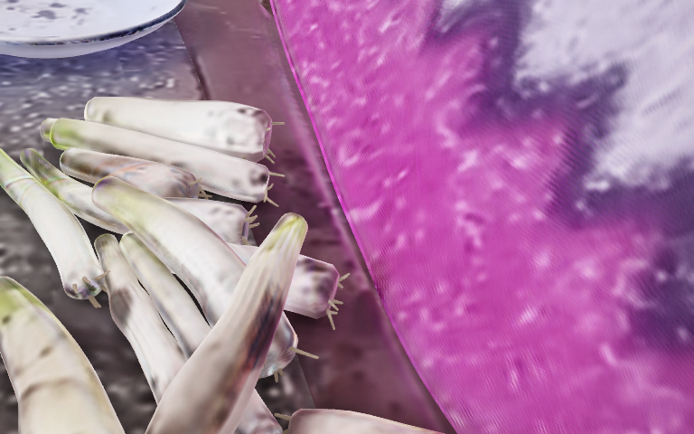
Estimate how far point x=271, y=307 lies from the white stalk near x=211, y=408 in the physical scene. (in mm)
Answer:
23 millimeters
How far back from the lens is the white stalk near x=211, y=408 (mm)?
Answer:
123 millimeters
Which is nearest the camera out of point x=52, y=174 and point x=682, y=138?
Answer:
Point x=682, y=138
So which is further, point x=271, y=307 or point x=69, y=291?
Answer:
Point x=69, y=291
How far are point x=619, y=162 and point x=682, y=138 from each other (mm)?
Answer:
13 millimeters
Not the pixel distance, the real one: how far is point x=423, y=162 from point x=428, y=273 (mm)?
Answer:
29 millimeters
